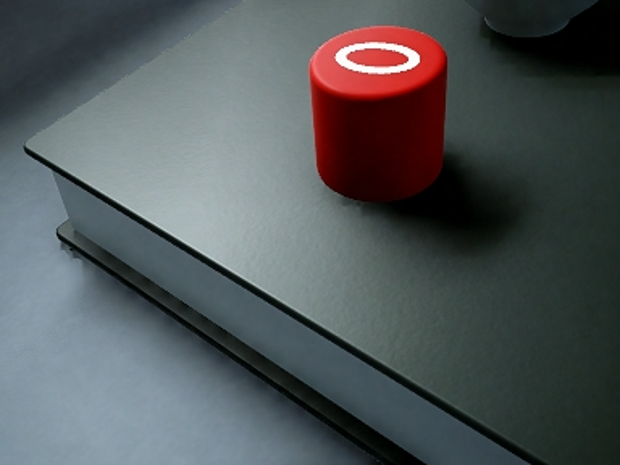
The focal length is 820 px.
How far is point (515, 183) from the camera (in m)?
0.18
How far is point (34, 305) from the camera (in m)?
0.22
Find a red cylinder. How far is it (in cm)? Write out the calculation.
Position in the image: (356, 126)
Edges: (377, 25), (377, 201)
Span in pixels = 201 − 25 = 176 px
Physical span ≈ 3.8 cm
Distance = focal length × physical span / span in pixels = 820 × 3.8 / 176 = 17.7 cm
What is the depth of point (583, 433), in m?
0.13
